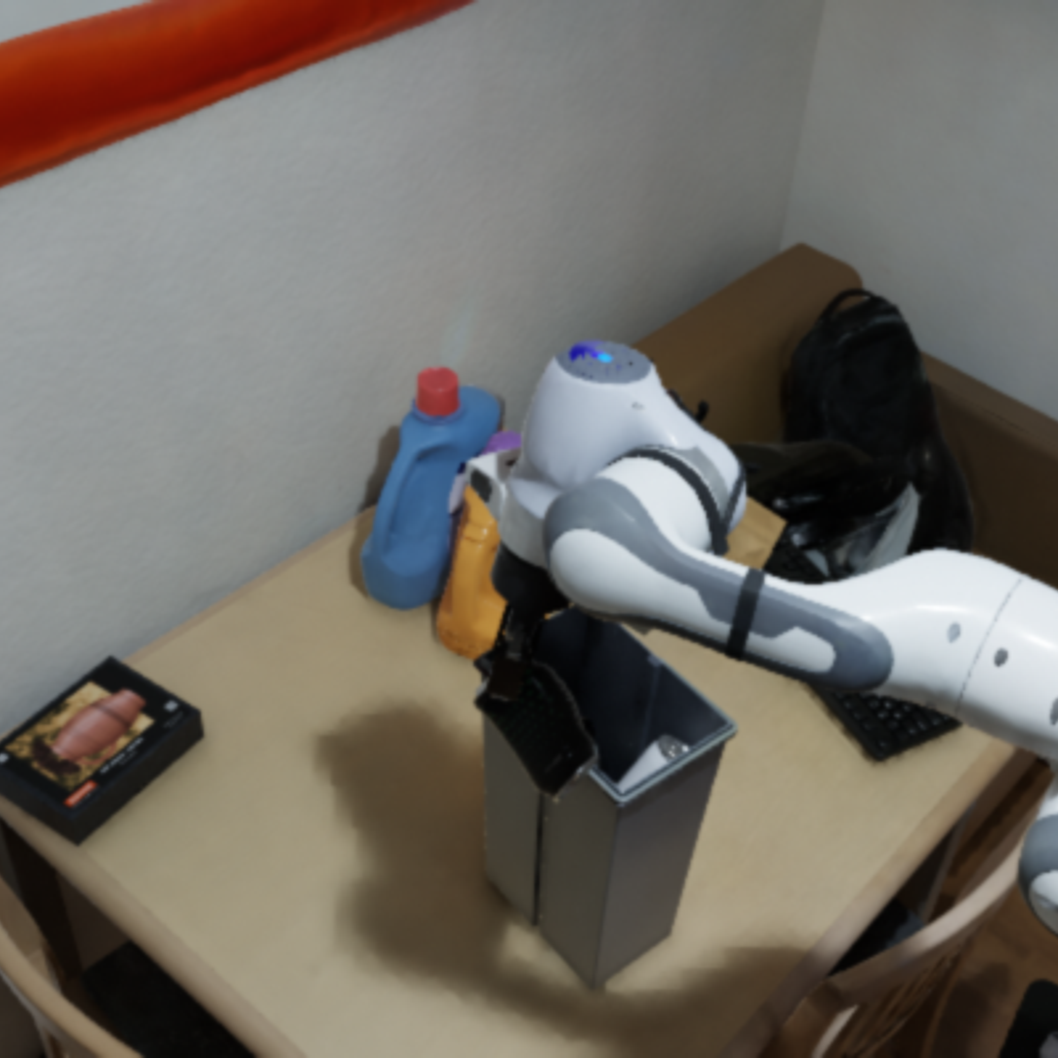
Planning a pinch grasp on the black box: how wide is it? Approximately 0.20 metres.
camera to the black box distance pls Approximately 1.75 metres.
